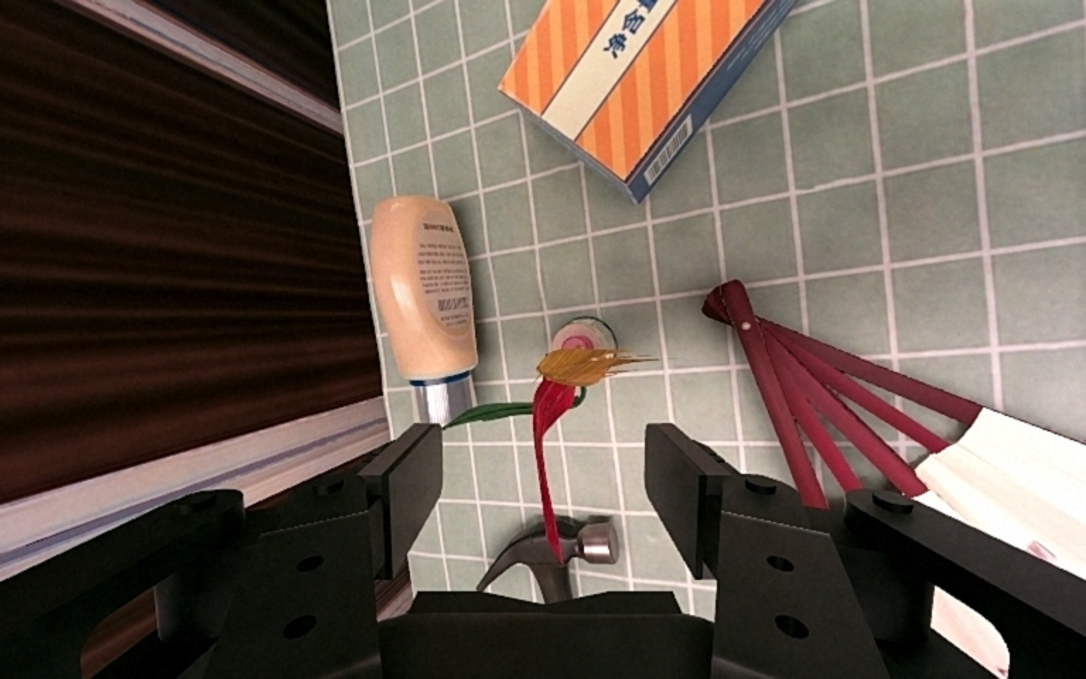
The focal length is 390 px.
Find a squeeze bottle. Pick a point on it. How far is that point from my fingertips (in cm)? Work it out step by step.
Where the fingertips would meet: pixel (543, 458), depth ≈ 11.2 cm
Squeeze bottle: pixel (429, 238), depth ≈ 24.0 cm
Ahead = object depth - fingertip depth = 24.0 - 11.2 = 12.8 cm
Right of the fingertips ≈ -7.1 cm
Down from the fingertips ≈ -9.8 cm
Total distance = √(ahead² + right² + down²) = √(12.8² + (-7.1)² + (-9.8)²) = 17.6 cm
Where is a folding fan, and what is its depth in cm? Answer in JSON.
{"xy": [1011, 459], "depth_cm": 18.3}
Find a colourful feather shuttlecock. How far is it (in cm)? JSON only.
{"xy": [588, 335], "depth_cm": 24.4}
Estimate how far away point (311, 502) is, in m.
0.064
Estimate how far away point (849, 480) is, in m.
0.197
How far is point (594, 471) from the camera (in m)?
0.266
